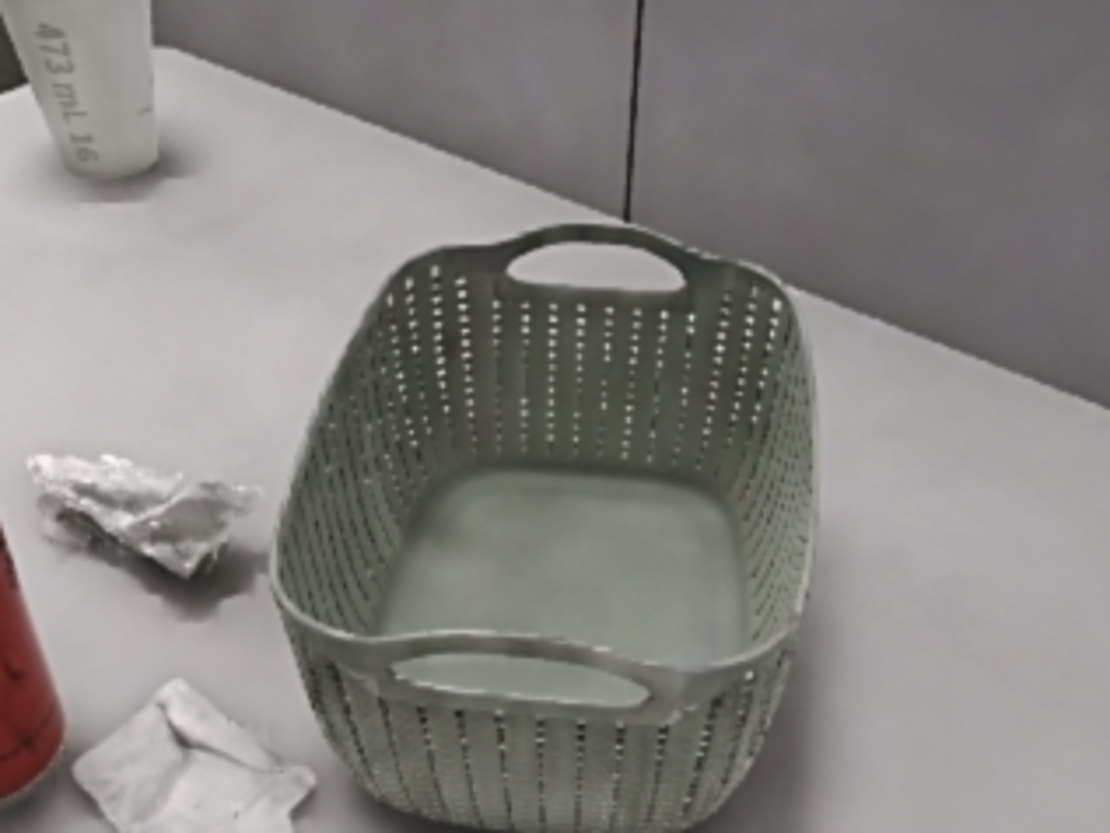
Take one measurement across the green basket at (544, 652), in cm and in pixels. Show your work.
True size ~ 16.1 cm
Edges: (284, 487), (811, 563)
Size in the image = sqrt((811 - 284)**2 + (563 - 487)**2) = 532 px
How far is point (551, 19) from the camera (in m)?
0.672
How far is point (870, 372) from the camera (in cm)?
60.5
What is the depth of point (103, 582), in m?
0.510
